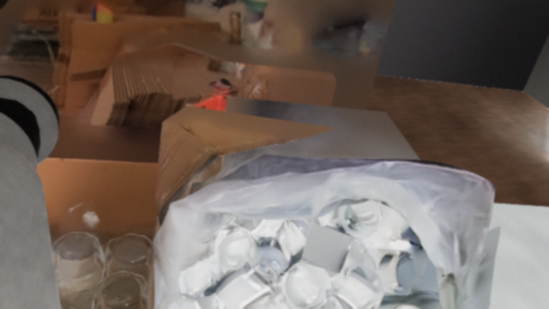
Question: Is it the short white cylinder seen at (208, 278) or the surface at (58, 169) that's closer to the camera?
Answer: short white cylinder seen at (208, 278)

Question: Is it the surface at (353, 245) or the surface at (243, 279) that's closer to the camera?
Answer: surface at (243, 279)

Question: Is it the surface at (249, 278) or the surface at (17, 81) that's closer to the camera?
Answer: surface at (17, 81)

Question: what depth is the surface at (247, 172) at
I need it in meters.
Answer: 0.760

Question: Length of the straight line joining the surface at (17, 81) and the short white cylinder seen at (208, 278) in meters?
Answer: 0.496

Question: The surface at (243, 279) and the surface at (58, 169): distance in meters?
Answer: 0.558

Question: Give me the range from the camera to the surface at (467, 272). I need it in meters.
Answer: 0.719

